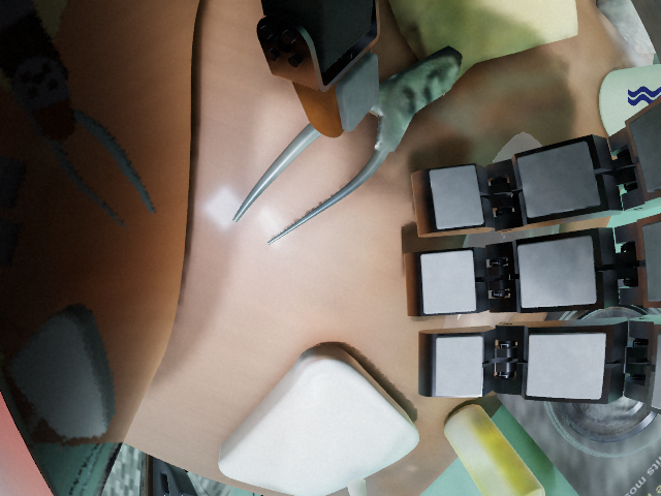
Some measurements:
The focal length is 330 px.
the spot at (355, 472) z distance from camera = 190 mm
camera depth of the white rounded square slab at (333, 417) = 176 mm
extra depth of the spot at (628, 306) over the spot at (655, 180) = 72 mm
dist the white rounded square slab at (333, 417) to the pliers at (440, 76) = 197 mm
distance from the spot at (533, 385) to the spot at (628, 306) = 108 mm
